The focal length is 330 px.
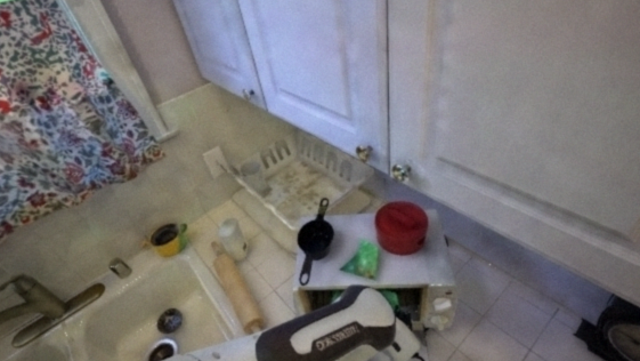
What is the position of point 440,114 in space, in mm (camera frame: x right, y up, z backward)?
(149, 81, -414)

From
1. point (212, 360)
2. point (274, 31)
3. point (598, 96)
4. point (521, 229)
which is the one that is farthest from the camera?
point (274, 31)

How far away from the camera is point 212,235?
1182 millimetres

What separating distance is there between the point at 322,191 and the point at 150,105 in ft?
2.080

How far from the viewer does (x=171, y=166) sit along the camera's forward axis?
3.622 feet

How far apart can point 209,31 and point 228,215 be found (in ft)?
2.188

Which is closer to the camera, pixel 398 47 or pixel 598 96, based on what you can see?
pixel 598 96

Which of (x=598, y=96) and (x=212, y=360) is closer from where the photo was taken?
(x=598, y=96)

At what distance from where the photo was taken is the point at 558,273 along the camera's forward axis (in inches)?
31.05

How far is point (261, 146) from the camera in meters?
1.315

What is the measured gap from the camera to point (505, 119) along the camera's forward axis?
35.2 centimetres

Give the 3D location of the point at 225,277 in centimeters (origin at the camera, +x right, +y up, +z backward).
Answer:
(-27.9, -28.3, -97.2)

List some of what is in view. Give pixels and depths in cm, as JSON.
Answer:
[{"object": "red container", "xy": [398, 221], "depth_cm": 76.5}, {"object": "black measuring cup", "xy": [315, 237], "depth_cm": 83.3}, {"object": "cabinet door", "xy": [299, 62], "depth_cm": 58.8}, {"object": "wooden rolling pin", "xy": [250, 318], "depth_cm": 86.2}, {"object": "whitish cylindrical container", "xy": [235, 246], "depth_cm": 102.9}, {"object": "white dish rack", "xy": [289, 209], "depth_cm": 120.0}]

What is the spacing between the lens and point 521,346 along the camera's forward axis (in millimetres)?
777

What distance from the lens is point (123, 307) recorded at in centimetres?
108.0

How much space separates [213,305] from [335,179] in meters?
0.629

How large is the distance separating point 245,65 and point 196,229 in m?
0.700

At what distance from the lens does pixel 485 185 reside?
16.64 inches
